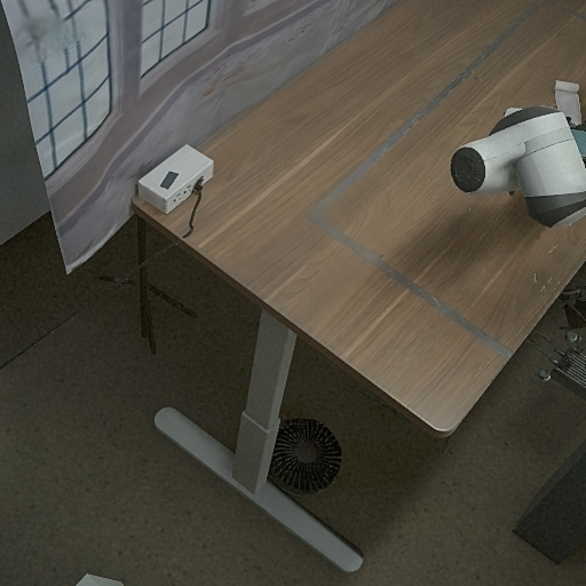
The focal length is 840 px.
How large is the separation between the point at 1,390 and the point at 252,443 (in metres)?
0.77

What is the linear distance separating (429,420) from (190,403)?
3.513 ft

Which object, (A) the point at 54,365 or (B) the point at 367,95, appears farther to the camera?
(A) the point at 54,365

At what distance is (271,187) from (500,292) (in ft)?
1.61

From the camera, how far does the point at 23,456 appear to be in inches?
85.80

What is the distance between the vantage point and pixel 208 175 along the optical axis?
5.365ft

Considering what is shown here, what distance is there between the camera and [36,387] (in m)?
2.30

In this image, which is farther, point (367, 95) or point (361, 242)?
point (367, 95)

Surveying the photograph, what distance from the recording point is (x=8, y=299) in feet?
8.06

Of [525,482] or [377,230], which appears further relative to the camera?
[525,482]

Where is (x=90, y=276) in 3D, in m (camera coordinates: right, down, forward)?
(-0.614, -0.050, 2.541)

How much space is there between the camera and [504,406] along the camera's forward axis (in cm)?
244.9

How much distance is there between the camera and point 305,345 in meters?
2.49

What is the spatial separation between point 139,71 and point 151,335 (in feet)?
3.47

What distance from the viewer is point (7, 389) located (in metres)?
2.29

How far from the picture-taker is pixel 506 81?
195.2 cm

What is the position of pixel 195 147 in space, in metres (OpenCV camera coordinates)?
(-0.199, -0.297, 1.702)

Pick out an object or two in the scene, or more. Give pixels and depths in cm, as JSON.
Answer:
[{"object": "white power strip box", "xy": [169, 177], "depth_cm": 157.8}]
